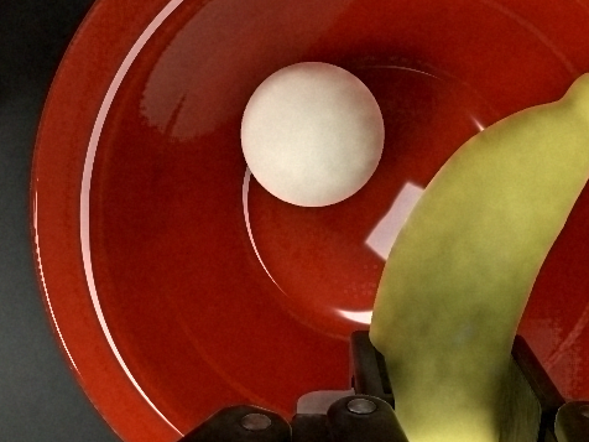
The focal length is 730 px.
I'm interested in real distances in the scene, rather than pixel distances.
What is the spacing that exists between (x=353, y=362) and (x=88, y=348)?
0.07 meters

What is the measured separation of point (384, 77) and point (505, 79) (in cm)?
3.6

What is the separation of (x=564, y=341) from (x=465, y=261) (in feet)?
0.26

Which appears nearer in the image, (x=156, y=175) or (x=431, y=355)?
(x=431, y=355)

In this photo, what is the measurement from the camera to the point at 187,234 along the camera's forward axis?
211mm

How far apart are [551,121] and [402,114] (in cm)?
7.9

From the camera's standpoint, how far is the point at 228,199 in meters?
0.22

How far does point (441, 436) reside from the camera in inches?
5.93

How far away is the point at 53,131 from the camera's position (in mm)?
178

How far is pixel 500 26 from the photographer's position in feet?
0.62

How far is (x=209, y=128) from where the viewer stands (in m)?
0.21

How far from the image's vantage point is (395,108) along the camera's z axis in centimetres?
21.9

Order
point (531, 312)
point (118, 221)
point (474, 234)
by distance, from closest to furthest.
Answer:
point (474, 234), point (118, 221), point (531, 312)

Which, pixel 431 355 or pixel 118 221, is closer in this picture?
pixel 431 355

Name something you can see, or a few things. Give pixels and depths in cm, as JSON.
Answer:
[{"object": "yellow banana", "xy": [472, 299], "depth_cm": 14.0}, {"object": "white ball", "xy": [328, 131], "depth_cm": 18.3}]

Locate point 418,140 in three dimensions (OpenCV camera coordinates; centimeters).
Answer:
(3.8, -2.4, 22.0)

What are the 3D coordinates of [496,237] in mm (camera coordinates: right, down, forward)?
(39, 3, 139)

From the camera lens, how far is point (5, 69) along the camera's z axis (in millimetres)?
228
